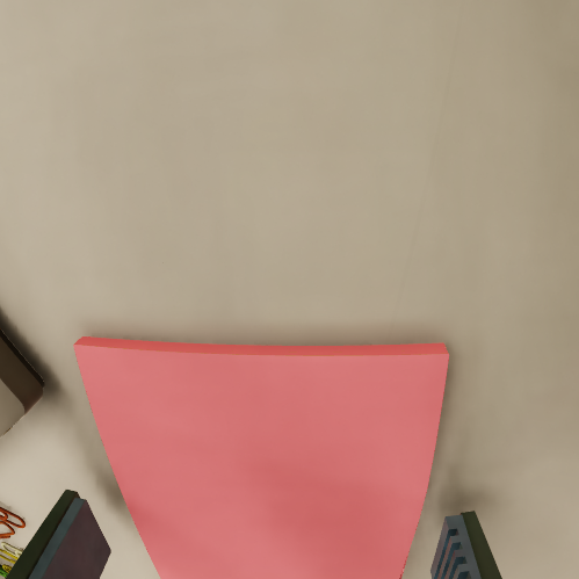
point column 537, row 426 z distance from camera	3.6 inches
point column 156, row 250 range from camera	3.2 inches
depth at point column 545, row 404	3.5 inches
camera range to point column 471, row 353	3.3 inches
